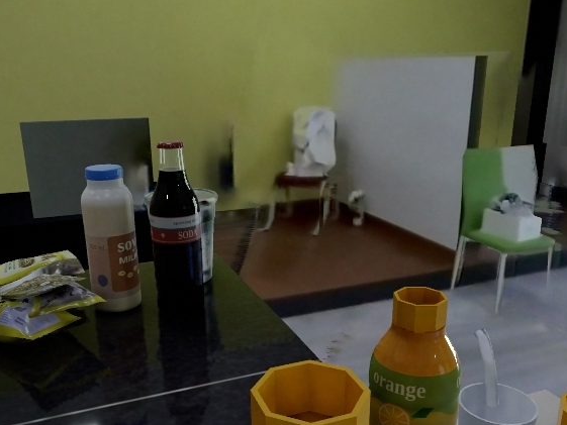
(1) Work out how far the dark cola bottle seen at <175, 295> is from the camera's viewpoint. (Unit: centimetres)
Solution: 64.0
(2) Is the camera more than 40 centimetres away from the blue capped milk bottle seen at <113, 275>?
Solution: Yes.
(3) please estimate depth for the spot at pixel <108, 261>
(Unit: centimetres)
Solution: 63.9
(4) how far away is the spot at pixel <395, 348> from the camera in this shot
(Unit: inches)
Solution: 11.1
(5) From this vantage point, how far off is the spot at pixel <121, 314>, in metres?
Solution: 0.656
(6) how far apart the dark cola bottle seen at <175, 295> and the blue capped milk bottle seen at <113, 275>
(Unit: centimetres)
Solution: 7.2
